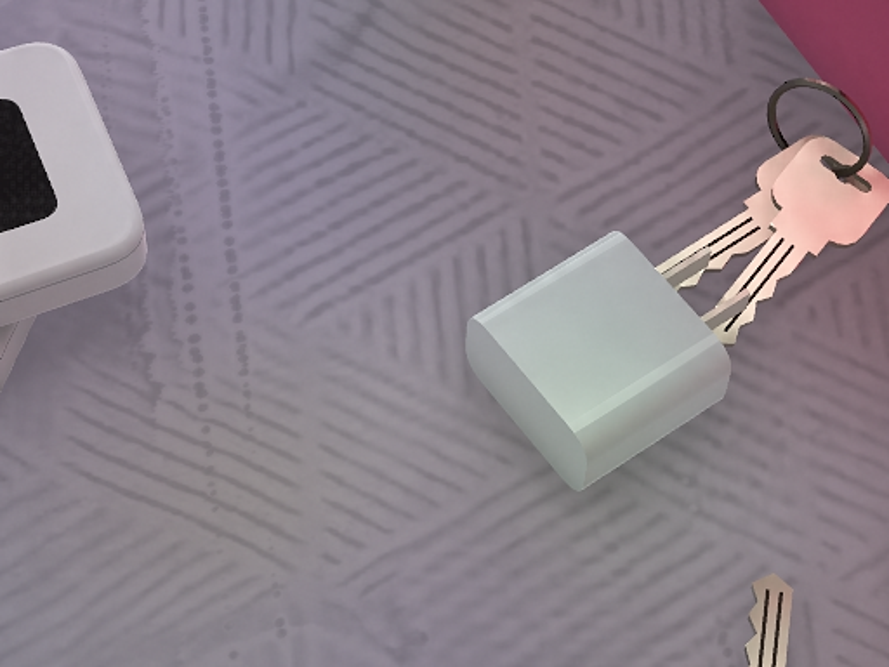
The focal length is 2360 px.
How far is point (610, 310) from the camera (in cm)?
47.2
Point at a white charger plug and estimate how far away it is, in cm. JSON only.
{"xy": [565, 343], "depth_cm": 46.8}
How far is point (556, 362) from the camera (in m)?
0.465
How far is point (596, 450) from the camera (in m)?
0.460
